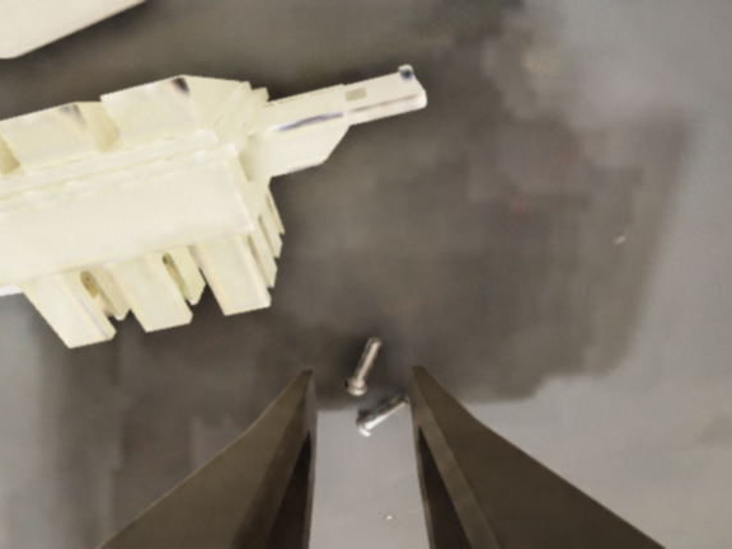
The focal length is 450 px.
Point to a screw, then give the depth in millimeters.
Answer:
(357, 388), 120 millimeters

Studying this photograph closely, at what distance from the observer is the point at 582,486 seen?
0.490 feet

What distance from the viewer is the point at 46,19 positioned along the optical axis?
6.8cm

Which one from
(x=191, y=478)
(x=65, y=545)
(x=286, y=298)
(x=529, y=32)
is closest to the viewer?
(x=191, y=478)

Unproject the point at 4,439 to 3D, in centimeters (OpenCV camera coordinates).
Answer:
(-10.5, 4.8, 13.2)

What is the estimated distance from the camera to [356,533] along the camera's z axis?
15.8 cm

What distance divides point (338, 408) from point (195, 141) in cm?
9.0

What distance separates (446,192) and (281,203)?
37 millimetres

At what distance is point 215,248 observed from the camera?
2.86 inches

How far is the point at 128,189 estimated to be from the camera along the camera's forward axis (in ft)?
0.213

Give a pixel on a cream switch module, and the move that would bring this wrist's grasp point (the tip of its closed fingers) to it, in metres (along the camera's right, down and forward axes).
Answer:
[196, 179], offset (-0.024, -0.043, -0.052)

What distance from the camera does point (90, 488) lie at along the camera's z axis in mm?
143

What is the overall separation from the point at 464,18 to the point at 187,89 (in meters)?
0.055

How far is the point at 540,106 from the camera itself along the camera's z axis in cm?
9.2

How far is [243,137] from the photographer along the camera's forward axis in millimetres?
65

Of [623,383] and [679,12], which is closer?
[679,12]

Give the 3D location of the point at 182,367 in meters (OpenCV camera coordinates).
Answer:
(-0.049, 0.025, 0.121)

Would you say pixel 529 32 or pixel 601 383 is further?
pixel 601 383

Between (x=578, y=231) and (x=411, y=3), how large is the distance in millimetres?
62
